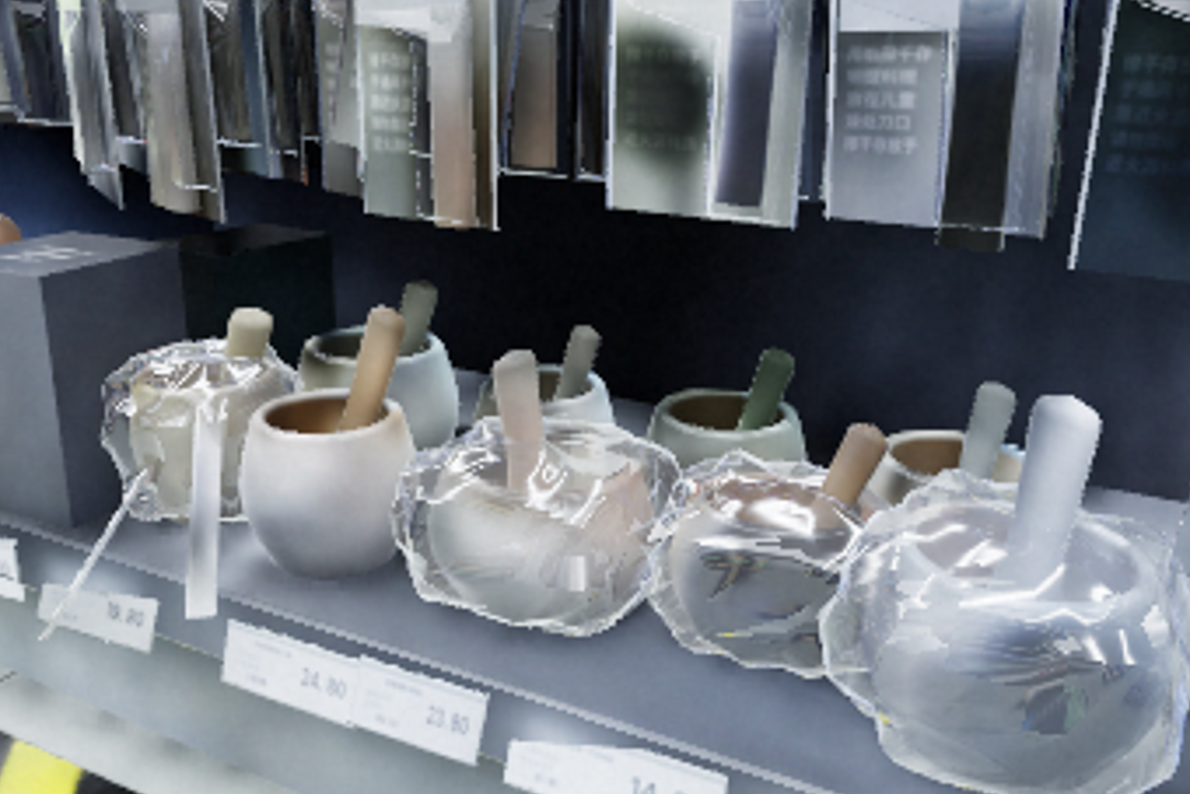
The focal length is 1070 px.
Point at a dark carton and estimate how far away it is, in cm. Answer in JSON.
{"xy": [43, 428], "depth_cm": 72.6}
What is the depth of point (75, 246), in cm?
78.0
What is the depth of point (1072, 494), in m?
0.50
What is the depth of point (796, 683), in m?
0.58
